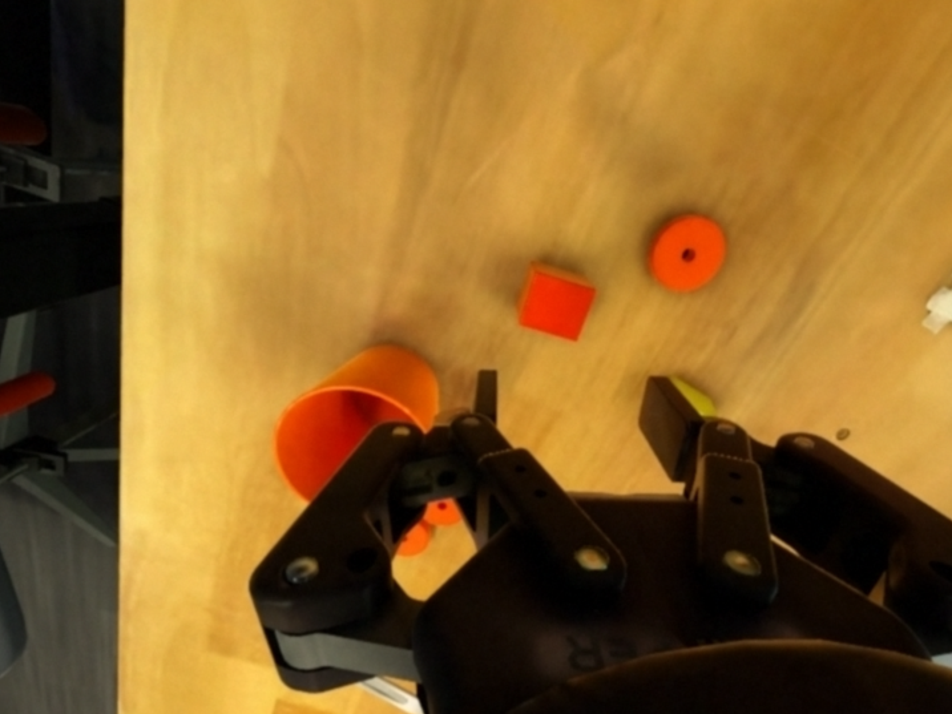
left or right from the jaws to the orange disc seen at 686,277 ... right
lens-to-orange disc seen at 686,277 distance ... 242 millimetres
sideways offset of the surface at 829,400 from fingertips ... 185 millimetres to the right
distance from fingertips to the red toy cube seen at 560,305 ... 73 millimetres
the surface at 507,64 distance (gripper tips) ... 159 millimetres
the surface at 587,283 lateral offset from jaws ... 20 millimetres to the right
